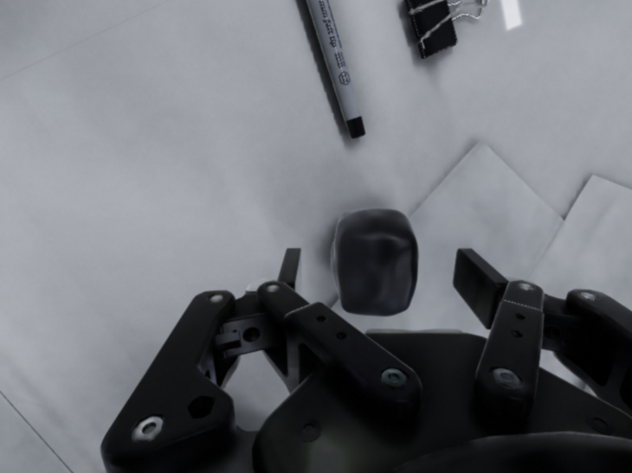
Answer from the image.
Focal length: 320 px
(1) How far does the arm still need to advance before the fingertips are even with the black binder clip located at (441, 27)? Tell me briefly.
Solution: 2.7 centimeters forward.
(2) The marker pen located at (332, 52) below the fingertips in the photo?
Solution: No.
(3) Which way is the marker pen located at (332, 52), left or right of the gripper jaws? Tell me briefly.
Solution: Left, judging by the image.
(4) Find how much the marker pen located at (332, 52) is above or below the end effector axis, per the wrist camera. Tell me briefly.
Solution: 10.4 centimeters up in the wrist view.
